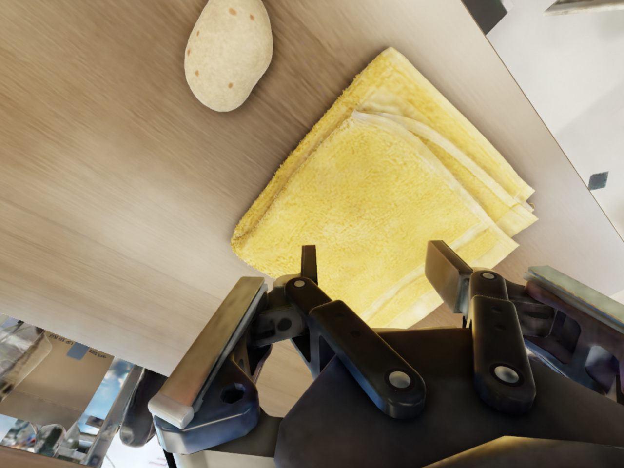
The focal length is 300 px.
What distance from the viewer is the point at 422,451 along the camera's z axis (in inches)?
2.45

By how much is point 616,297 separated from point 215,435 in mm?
1821

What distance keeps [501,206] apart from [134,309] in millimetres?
341

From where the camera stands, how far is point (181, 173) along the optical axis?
22.2 centimetres

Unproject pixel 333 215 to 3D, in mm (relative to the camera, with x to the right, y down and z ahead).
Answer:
(15, -13, 215)

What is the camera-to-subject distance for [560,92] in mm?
842

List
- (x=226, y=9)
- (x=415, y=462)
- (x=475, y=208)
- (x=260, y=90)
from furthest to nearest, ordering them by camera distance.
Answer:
1. (x=475, y=208)
2. (x=260, y=90)
3. (x=226, y=9)
4. (x=415, y=462)

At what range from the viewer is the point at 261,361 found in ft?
0.375

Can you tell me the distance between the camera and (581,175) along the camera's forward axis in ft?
3.219

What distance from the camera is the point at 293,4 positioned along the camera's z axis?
16.6cm

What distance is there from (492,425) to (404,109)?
168 millimetres

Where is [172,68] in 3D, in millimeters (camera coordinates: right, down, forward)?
(-84, -99, 183)

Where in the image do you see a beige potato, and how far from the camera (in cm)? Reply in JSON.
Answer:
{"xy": [233, 57], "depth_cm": 15.0}

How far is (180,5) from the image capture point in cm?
16.5

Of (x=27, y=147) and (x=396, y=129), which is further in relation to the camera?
(x=27, y=147)

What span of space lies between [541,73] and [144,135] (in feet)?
3.329

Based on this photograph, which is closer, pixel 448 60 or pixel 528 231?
pixel 448 60

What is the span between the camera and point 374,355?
7.9 centimetres
